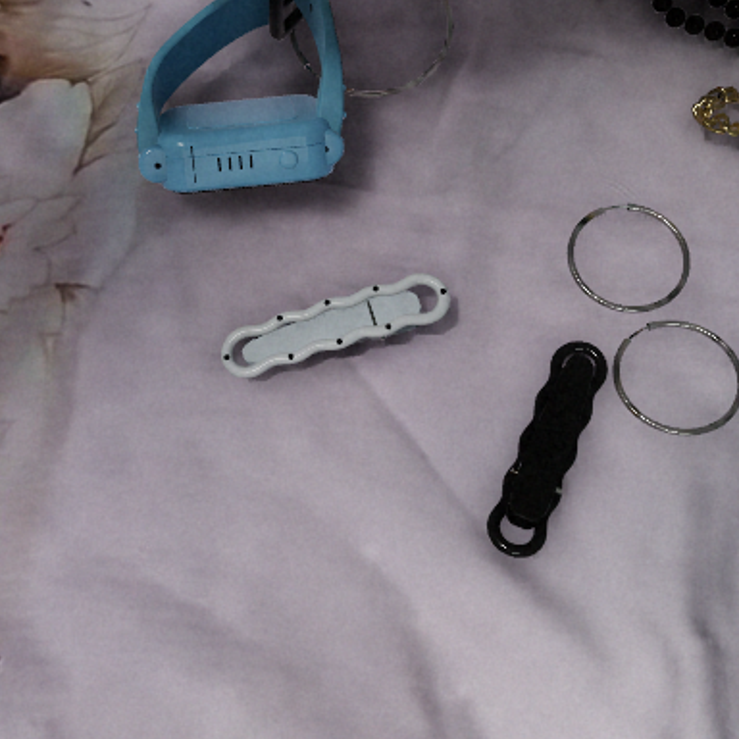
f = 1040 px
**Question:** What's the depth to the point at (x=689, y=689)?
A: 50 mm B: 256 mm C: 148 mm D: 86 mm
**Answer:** B

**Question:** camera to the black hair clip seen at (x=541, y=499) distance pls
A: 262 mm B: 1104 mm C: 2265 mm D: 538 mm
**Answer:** A

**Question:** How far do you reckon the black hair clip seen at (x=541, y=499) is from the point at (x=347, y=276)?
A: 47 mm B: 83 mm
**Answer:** B

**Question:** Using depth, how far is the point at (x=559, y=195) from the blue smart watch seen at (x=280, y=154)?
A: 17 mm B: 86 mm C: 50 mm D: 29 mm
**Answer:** B

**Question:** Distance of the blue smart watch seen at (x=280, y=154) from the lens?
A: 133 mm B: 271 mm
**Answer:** B

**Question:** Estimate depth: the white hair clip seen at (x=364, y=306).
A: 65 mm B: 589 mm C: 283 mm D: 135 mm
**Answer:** C

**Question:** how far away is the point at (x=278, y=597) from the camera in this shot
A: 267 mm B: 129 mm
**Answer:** A

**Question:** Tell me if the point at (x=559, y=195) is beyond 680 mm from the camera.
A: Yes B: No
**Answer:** B

